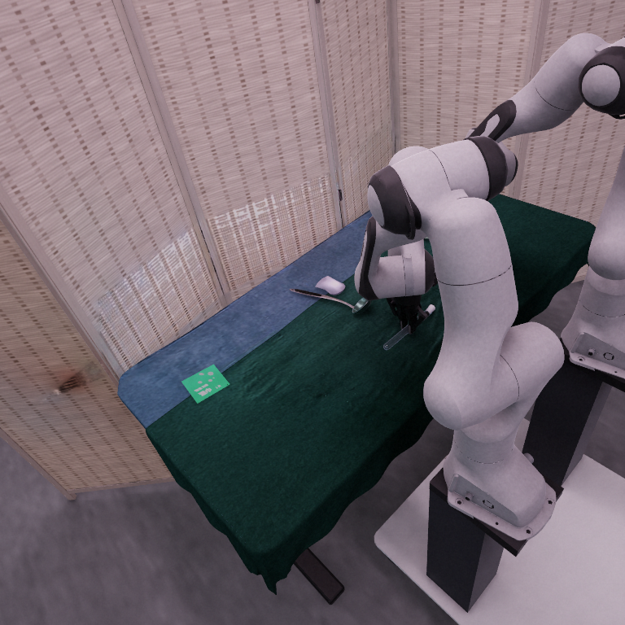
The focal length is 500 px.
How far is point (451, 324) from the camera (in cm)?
76.8
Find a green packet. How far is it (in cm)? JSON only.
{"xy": [202, 387], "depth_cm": 136.1}
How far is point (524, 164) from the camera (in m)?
1.921
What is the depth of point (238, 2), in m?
1.301
